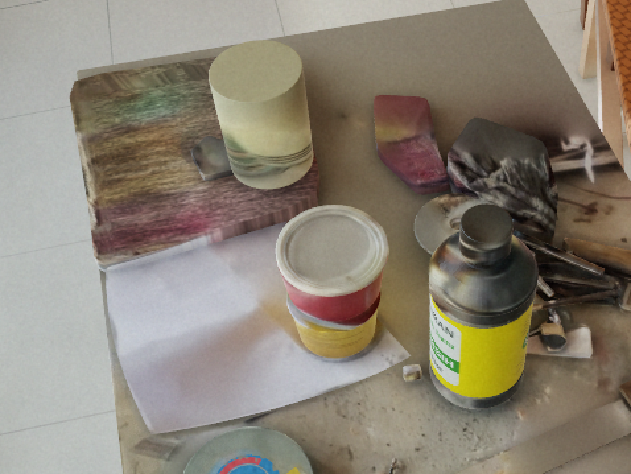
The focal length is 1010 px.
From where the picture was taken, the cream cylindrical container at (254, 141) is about 1.098m away.
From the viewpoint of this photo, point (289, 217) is 1.171m away.
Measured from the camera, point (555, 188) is 1.131m away.
